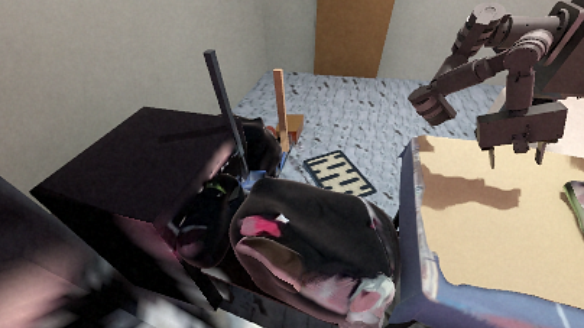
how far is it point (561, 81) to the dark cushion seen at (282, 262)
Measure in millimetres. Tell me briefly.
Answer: It's about 1063 mm.
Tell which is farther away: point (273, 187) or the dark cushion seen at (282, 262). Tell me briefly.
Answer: Farther: point (273, 187)
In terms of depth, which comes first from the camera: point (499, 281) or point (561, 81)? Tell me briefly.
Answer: Point (499, 281) is the nearer one.
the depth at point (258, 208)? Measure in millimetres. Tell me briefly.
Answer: Depth: 771 mm.
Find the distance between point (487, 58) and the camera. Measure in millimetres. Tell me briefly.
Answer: It's about 675 mm away.
